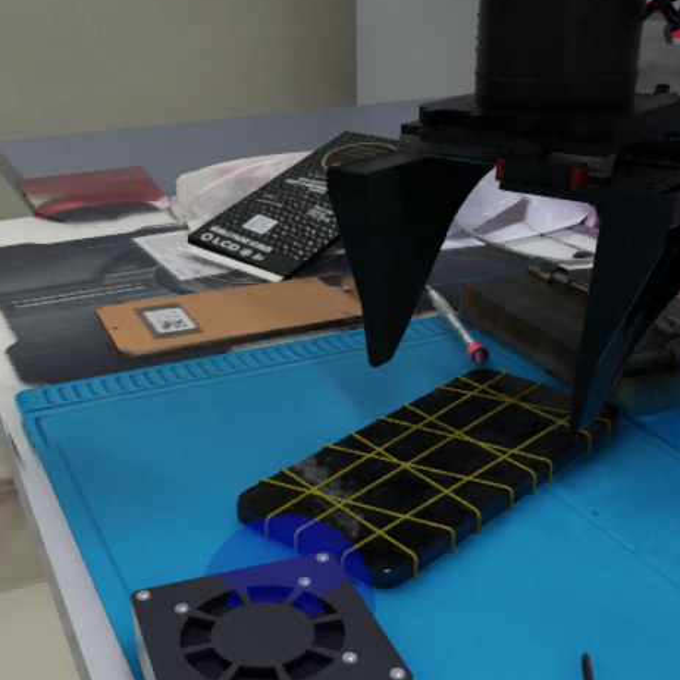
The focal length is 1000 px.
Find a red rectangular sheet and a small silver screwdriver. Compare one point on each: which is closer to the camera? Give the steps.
Red rectangular sheet: at (80, 199), depth ~ 83.8 cm
Small silver screwdriver: at (476, 354), depth ~ 49.0 cm
Depths: 49.0 < 83.8
Closer: small silver screwdriver
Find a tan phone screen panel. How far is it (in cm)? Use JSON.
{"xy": [241, 317], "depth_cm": 55.4}
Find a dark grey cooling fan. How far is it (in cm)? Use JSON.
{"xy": [291, 589], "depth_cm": 28.2}
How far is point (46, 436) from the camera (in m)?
0.436
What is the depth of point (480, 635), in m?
0.304
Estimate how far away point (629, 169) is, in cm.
34.7
